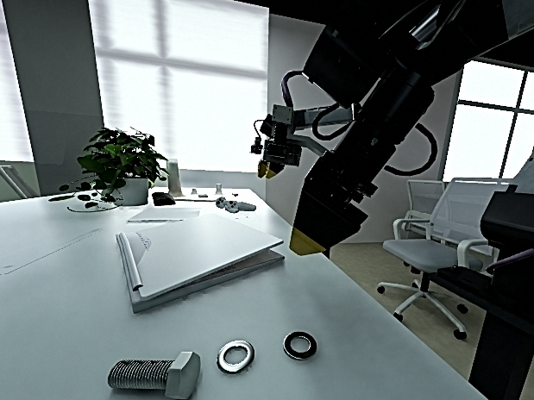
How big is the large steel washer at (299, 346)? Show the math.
Physical size ≈ 3.6 cm
Edges: (282, 346), (316, 346)
Apparent size = 316 - 282 = 34 px
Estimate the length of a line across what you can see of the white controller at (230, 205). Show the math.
Physical size ≈ 20.0 cm
Edges: (215, 202), (254, 211)
Apparent size = √((254 - 215)² + (211 - 202)²) = 40 px
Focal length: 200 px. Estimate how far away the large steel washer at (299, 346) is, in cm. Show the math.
Distance = focal length × physical size / apparent size = 200 × 3.6 / 34 = 21.2 cm
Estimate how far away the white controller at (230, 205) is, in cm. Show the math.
Distance = focal length × physical size / apparent size = 200 × 20.0 / 40 = 100.0 cm
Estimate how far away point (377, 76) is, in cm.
19.2
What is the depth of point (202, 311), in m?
0.27
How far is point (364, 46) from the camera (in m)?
0.18
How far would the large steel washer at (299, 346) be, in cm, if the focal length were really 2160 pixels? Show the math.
Distance = focal length × physical size / apparent size = 2160 × 3.6 / 34 = 228.7 cm
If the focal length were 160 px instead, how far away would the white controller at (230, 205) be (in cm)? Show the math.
Distance = focal length × physical size / apparent size = 160 × 20.0 / 40 = 80.0 cm
